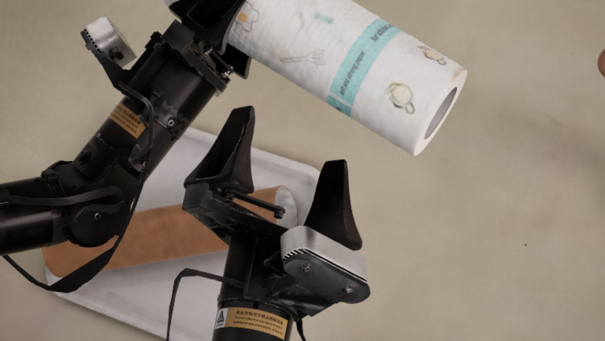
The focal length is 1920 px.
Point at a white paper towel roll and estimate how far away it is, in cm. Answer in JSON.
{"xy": [344, 55], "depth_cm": 151.8}
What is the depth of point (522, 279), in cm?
165.8
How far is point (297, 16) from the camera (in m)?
1.53
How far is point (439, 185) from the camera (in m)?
1.72
